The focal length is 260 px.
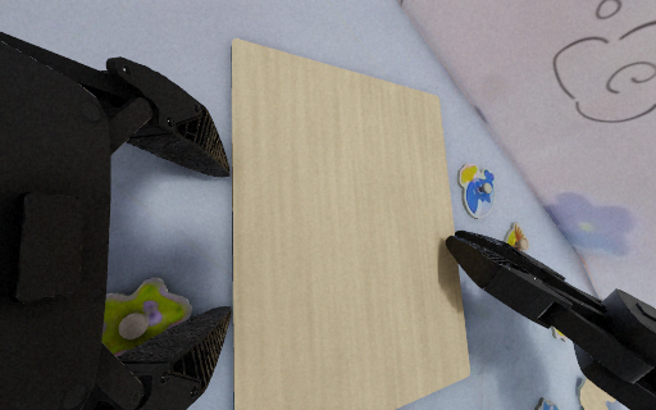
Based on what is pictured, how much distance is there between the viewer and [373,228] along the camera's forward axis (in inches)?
9.14

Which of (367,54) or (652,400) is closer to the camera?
(652,400)

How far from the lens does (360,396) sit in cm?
20.5

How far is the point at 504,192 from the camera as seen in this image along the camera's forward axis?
34.4cm

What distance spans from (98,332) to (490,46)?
367mm

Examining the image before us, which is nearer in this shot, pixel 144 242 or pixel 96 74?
pixel 96 74

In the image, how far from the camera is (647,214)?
29.8cm

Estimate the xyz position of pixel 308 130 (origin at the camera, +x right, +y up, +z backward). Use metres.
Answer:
(-0.017, 0.063, -0.216)

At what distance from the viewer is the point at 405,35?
0.297 meters

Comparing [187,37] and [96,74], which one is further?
[187,37]

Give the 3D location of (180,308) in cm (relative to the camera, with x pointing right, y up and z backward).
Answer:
(-9.2, -6.4, -16.1)

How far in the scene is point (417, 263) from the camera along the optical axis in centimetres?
25.0

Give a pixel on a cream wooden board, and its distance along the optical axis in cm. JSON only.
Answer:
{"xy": [387, 272], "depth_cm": 23.3}

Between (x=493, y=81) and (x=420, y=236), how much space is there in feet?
0.662

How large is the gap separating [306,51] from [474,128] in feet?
0.770

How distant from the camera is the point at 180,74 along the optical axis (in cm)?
18.3

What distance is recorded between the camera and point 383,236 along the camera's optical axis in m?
0.236

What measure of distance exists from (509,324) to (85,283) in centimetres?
39.3
